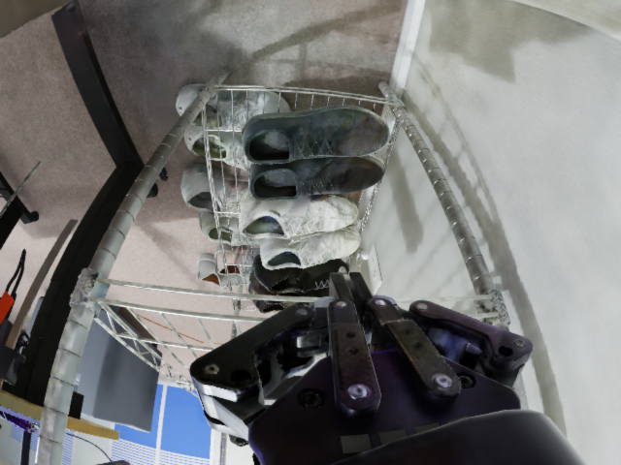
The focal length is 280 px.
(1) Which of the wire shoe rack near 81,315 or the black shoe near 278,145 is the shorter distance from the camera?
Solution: wire shoe rack
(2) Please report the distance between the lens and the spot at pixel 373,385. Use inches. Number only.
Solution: 2.7
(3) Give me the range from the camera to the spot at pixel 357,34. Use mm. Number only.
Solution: 513
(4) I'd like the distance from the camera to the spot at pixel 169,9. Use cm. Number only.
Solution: 43.5
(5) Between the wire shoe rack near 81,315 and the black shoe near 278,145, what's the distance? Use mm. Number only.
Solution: 451
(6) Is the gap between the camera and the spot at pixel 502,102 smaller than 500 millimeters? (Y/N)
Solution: Y
